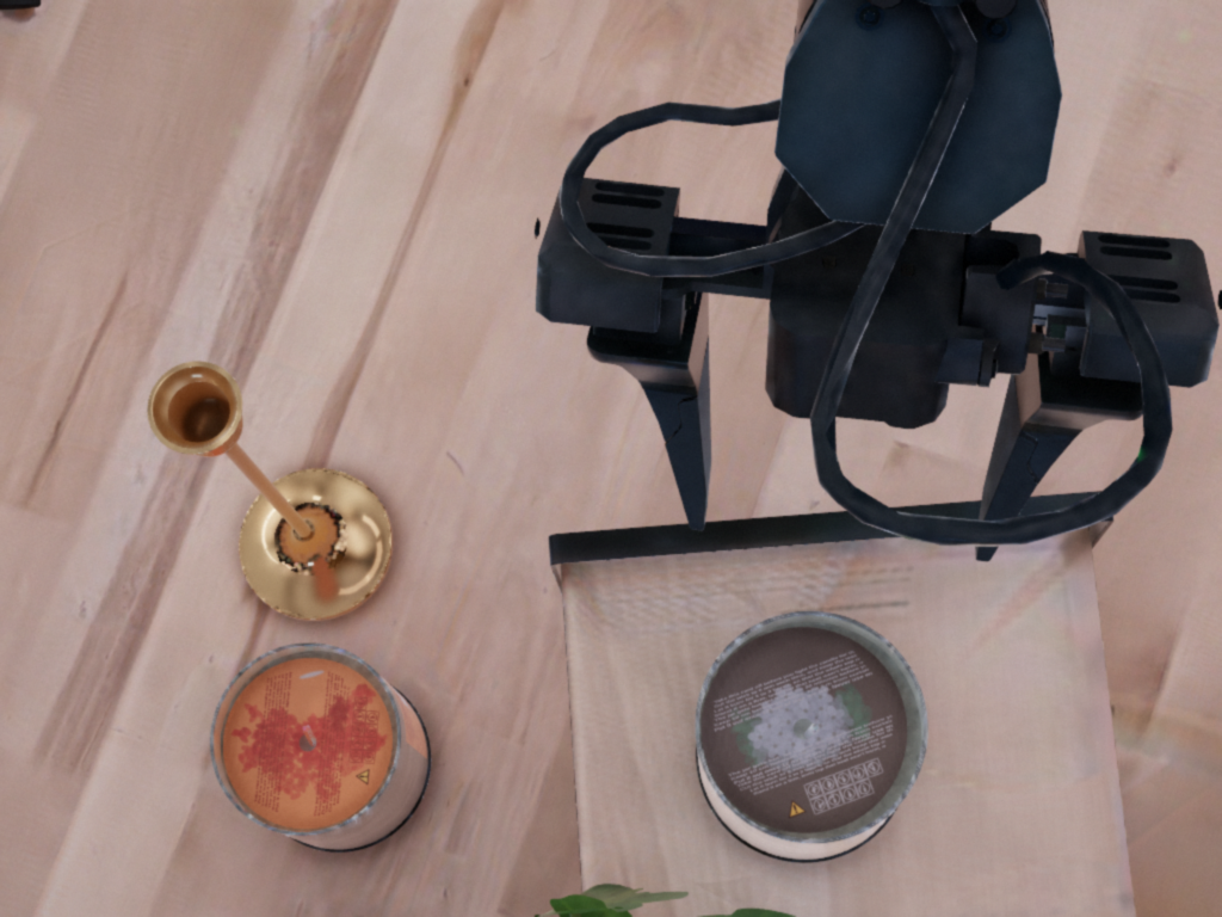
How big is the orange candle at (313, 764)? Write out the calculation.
True size ≈ 7.6 cm
Edge pixels: (283, 834), (361, 659)
Size in pixels = sqrt((361 - 283)^2 + (834 - 659)^2) = 192 px
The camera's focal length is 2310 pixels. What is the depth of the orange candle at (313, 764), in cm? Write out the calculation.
Depth = focal length * true size / size in pixels = 2310 * 7.6 / 192 = 91.4 cm
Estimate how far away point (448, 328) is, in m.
1.038
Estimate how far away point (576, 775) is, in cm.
84.1
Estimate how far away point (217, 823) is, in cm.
99.2
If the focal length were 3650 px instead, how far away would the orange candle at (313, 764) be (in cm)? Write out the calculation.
Depth = focal length * true size / size in pixels = 3650 * 7.6 / 192 = 144.5 cm
